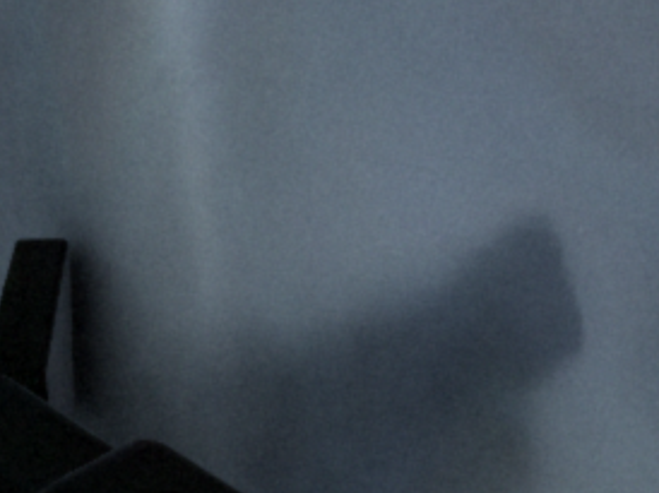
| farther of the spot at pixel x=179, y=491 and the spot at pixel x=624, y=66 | The spot at pixel x=624, y=66 |
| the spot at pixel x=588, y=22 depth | 19.4 cm |
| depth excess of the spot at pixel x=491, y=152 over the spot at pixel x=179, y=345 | 3.0 cm |
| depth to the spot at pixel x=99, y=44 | 14.3 cm |
